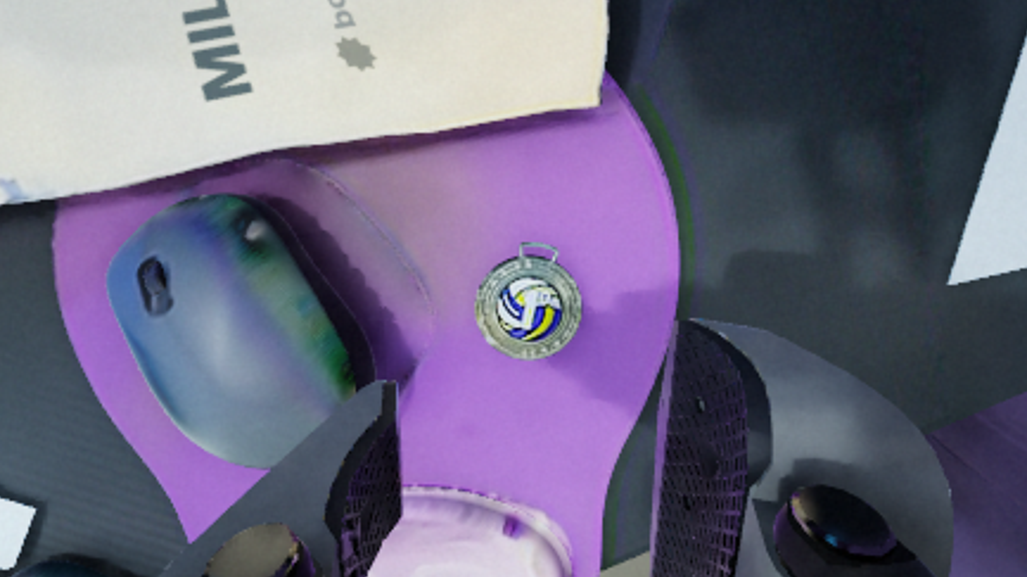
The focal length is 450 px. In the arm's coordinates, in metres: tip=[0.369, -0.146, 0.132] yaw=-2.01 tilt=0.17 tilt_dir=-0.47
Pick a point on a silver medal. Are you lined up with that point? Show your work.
Silver medal: pixel (518, 305)
Going straight down, the gripper lands at: (524, 325)
Error right in the image ≈ -0.002 m
Error up in the image ≈ 0.007 m
Image right, in the arm's axes = (cos(yaw), sin(yaw)) = (cos(-2.01), sin(-2.01)) = (-0.425, -0.905)
Image up, in the arm's axes = (-sin(yaw), cos(yaw)) = (0.905, -0.425)
Move = error right × image right + error up × image up = -0.002 × (-0.425, -0.905) + 0.007 × (0.905, -0.425) = (0.007, -0.001) m
New position = tip + move = (0.369, -0.146) + (0.007, -0.001) = (0.376, -0.147) m
Length of the move = √(0.007² + (-0.001)²) = 0.007 m
Lined up (within 0.02 m)? 0.007 < 0.02, so yes
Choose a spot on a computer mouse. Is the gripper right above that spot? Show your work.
Computer mouse: pixel (276, 319)
Going straight down, the gripper lands at: (524, 325)
Error right in the image ≈ -0.070 m
Error up in the image ≈ 0.009 m
Image right, in the arm's axes = (cos(yaw), sin(yaw)) = (cos(-2.01), sin(-2.01)) = (-0.425, -0.905)
Image up, in the arm's axes = (-sin(yaw), cos(yaw)) = (0.905, -0.425)
Move = error right × image right + error up × image up = -0.070 × (-0.425, -0.905) + 0.009 × (0.905, -0.425) = (0.038, 0.060) m
New position = tip + move = (0.369, -0.146) + (0.038, 0.060) = (0.407, -0.086) m
Length of the move = √(0.038² + 0.060²) = 0.071 m
Lined up (within 0.02 m)? 0.071 ≥ 0.02, so no
